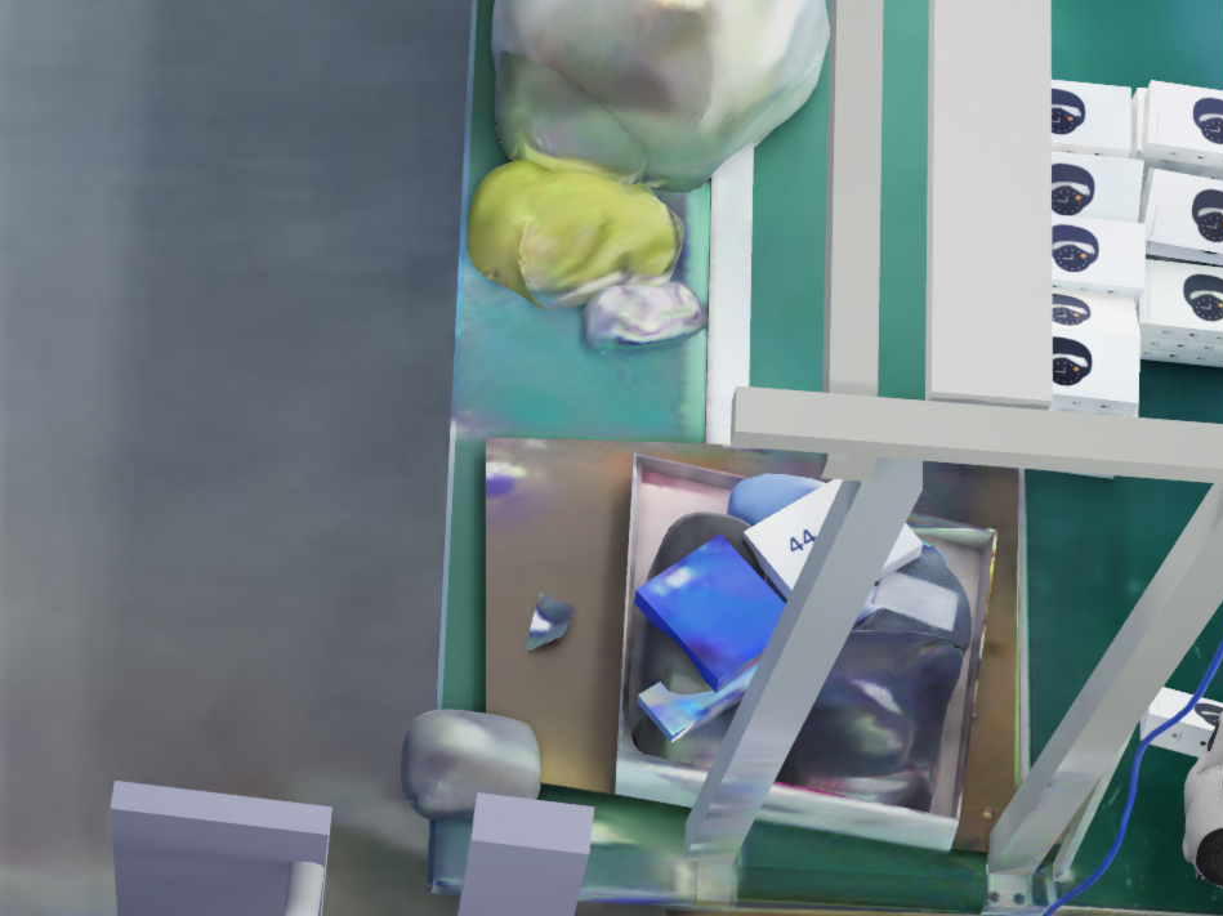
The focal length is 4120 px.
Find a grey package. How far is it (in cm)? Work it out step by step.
Position in the image: (436, 790)
Edge pixels: (401, 765), (539, 765)
Size in pixels = 539 - 401 = 138 px
True size ≈ 14.5 cm
Distance = focal length × true size / size in pixels = 4120 × 14.5 / 138 = 432.9 cm
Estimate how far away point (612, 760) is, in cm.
434.3
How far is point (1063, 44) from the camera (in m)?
4.787
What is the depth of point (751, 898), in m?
4.356
